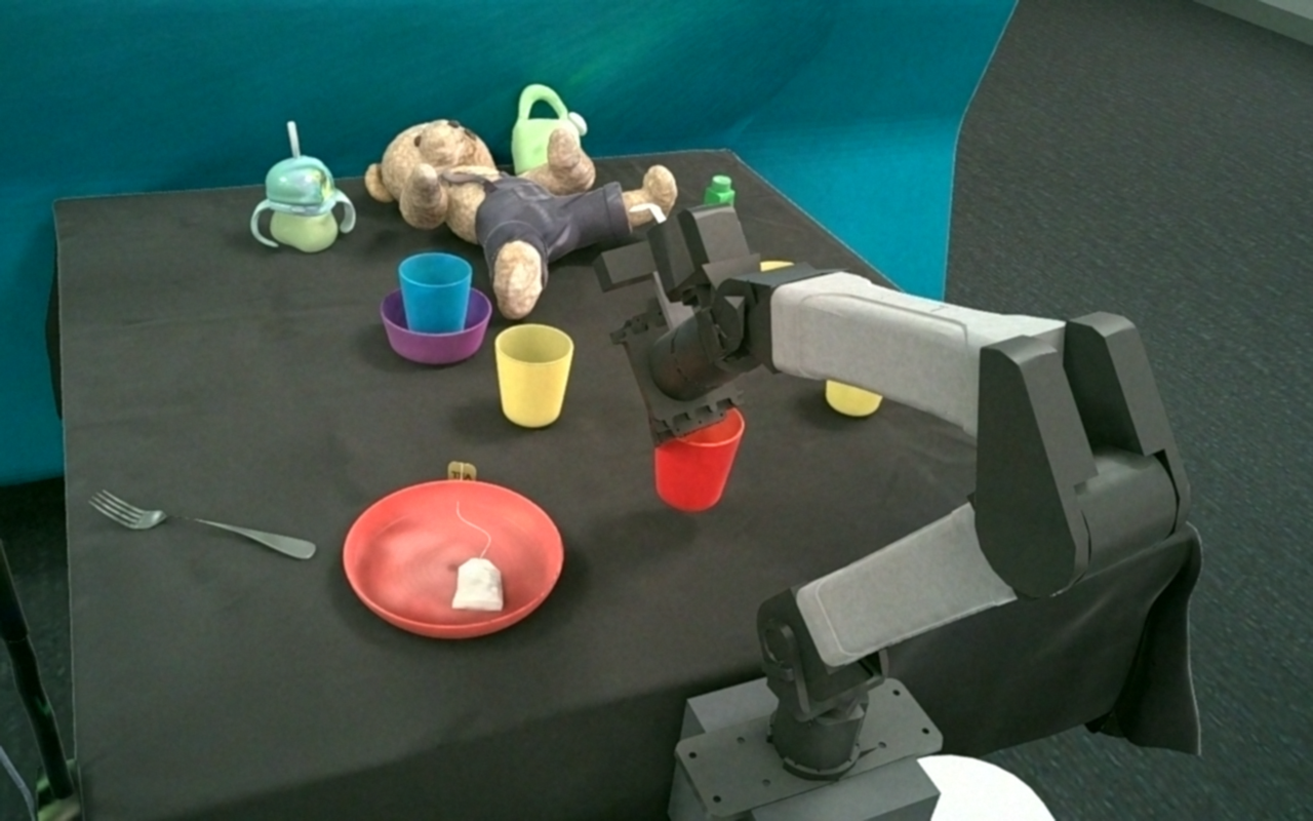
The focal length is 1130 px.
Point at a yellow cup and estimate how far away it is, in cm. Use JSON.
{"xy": [541, 350], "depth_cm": 115.0}
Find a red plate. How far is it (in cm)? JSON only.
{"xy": [418, 597], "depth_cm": 92.1}
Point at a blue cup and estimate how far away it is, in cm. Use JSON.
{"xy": [442, 296], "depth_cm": 118.5}
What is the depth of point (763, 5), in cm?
167.8
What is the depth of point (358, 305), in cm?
130.2
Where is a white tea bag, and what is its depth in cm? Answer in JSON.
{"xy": [479, 577], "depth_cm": 93.8}
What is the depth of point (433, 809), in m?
0.849
